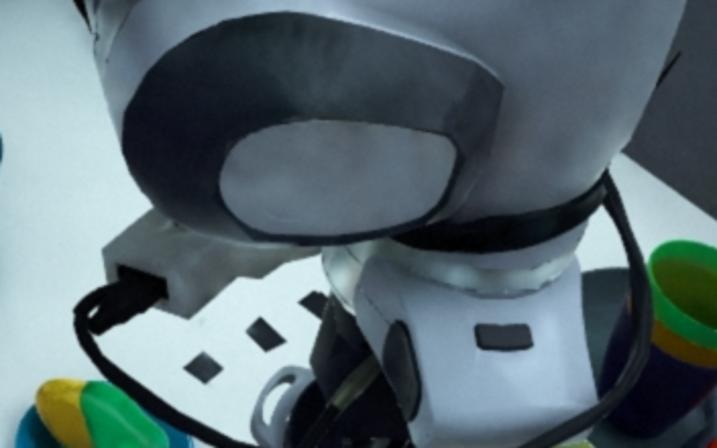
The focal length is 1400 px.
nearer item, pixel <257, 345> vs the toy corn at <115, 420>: toy corn at <115, 420>
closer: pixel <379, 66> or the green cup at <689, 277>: pixel <379, 66>
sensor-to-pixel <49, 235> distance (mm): 892
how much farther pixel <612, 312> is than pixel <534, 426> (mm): 485
